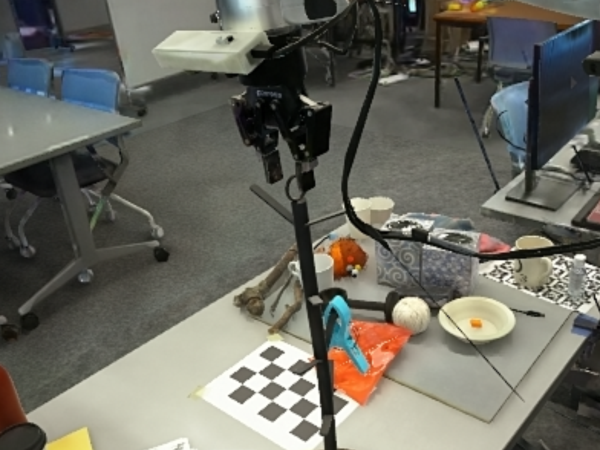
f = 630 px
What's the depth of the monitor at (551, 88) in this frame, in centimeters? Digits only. 161.5
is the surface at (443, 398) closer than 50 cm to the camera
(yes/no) No.
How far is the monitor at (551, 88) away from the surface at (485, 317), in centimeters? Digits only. 68.2
